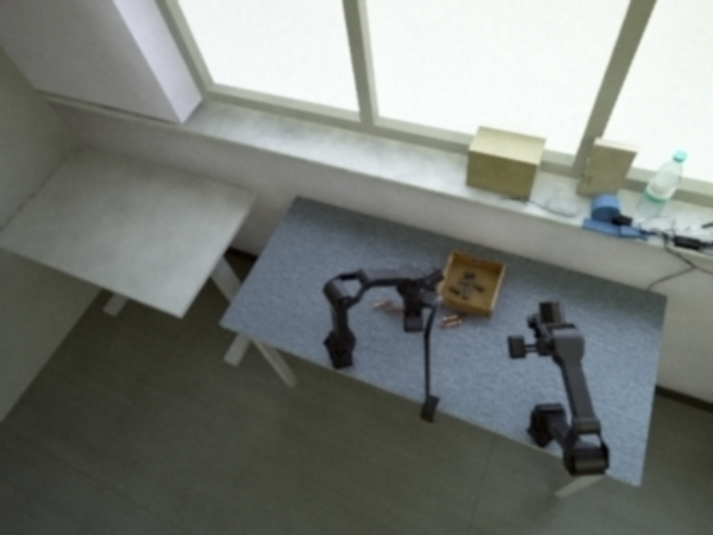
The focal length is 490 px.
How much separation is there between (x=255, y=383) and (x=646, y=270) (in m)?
1.73

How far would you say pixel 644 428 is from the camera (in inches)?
53.71

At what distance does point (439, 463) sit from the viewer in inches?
82.02

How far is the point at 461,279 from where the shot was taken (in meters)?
1.66

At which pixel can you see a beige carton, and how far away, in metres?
(495, 152), 1.399 metres

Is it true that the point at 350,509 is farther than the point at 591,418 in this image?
Yes

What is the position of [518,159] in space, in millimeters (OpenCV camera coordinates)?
(456, -303, 1375)

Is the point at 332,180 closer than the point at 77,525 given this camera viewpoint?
Yes

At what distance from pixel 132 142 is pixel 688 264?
217.2cm

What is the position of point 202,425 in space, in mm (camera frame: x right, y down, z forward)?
(-724, 744, 2301)

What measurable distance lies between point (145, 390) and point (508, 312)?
1817 mm

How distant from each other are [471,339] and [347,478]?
0.95 m

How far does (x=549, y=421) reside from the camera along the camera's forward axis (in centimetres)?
122.3

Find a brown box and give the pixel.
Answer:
(476, 304)

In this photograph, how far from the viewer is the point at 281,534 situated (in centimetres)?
201.9

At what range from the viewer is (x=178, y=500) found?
7.019 ft

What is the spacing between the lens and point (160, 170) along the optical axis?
85.82 inches

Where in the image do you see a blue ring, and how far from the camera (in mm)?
(606, 205), 1355 mm

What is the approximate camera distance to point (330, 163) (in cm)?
168.0

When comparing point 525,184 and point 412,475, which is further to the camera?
point 412,475
